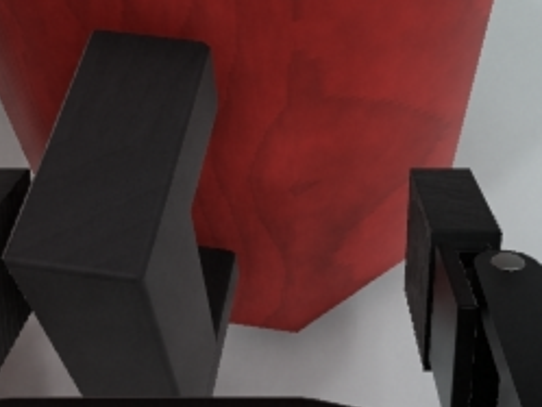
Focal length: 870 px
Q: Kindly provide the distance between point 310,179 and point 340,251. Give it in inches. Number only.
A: 1.3
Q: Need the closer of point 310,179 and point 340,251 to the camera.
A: point 310,179
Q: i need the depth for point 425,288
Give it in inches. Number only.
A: 3.9
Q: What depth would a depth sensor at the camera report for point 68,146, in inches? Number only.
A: 4.0
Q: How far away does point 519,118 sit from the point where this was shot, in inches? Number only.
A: 8.3
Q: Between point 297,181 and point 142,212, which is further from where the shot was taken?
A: point 297,181
